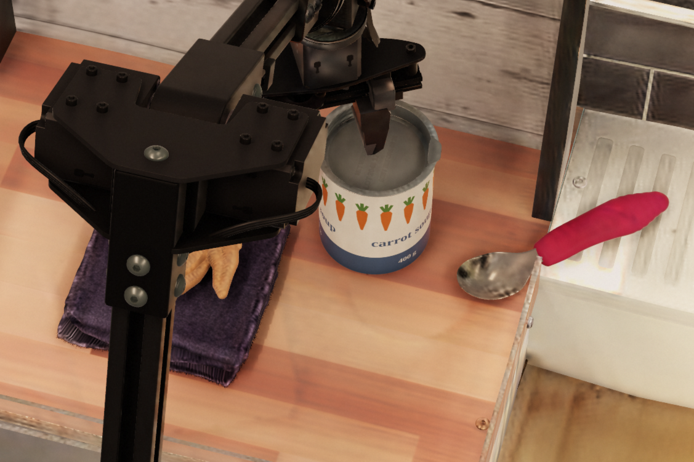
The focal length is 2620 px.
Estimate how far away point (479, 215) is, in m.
1.45
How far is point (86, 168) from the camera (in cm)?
97.7
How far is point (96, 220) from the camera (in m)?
0.96
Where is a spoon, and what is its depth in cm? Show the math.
Position in the image: (497, 282)
Edges: (462, 289), (669, 201)
Span in the image = sqrt((669 - 462)**2 + (289 - 201)**2) = 225 px
True span ~ 12.8 cm
Depth = focal length * true span / span in the image = 2620 * 12.8 / 225 = 149.0 cm
